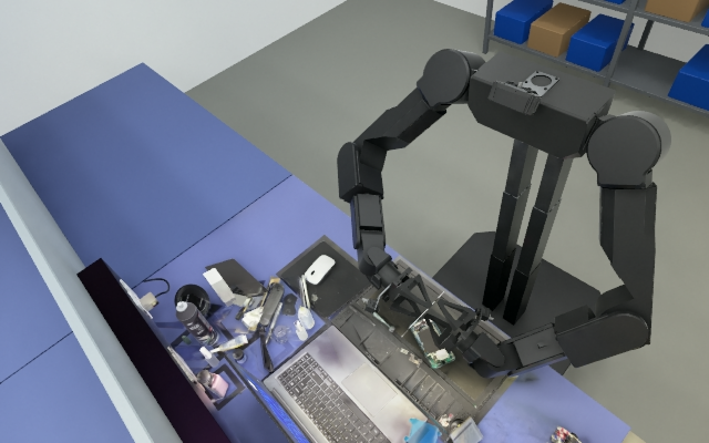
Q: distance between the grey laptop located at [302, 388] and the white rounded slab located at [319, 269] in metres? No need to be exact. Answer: Just about 0.4 metres.
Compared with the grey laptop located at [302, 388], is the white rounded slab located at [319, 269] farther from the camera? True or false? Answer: True
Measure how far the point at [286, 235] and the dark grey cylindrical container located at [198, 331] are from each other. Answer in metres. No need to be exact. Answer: About 0.4 metres apart.
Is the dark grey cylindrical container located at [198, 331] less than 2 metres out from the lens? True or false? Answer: True
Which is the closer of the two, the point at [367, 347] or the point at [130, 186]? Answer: The point at [367, 347] is nearer the lens.
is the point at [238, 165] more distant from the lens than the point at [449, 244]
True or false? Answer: False
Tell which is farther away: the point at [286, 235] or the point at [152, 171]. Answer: It's the point at [152, 171].
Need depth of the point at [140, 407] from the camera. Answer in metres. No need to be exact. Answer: Approximately 0.9 metres.
